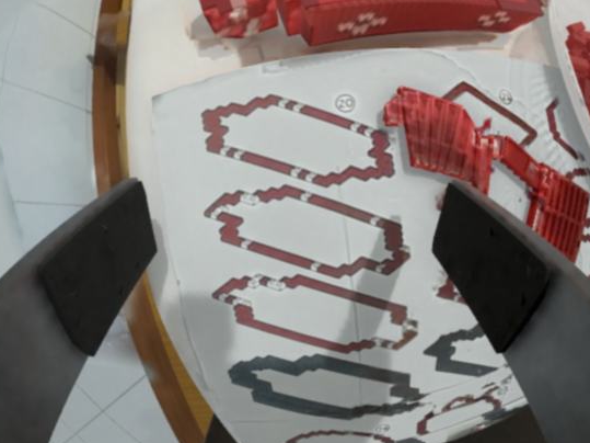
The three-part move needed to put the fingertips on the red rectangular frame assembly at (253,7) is 1.4 centimetres to the left, 6.6 centimetres up and 3.4 centimetres forward.
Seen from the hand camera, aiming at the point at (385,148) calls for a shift up.
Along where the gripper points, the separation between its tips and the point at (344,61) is 4.6 centimetres.
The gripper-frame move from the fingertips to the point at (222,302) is 3.1 centimetres to the left, 4.5 centimetres down and 1.4 centimetres forward.
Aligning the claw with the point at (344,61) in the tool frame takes 2.0 centimetres to the right and 4.5 centimetres up.
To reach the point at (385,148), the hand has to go right.
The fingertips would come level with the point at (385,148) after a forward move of 3.4 centimetres.
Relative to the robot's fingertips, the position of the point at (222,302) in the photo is lower.
